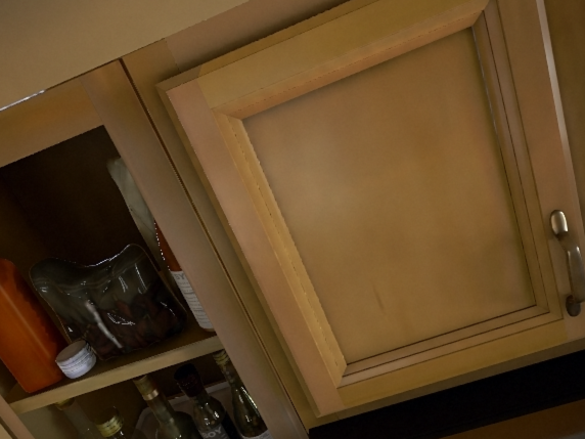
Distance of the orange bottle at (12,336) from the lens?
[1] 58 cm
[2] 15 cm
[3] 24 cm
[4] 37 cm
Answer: 1
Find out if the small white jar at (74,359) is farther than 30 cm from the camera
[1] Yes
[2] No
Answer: 1
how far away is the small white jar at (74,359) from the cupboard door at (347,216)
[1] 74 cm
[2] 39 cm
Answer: 2
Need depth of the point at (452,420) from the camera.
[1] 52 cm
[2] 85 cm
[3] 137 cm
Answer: 1
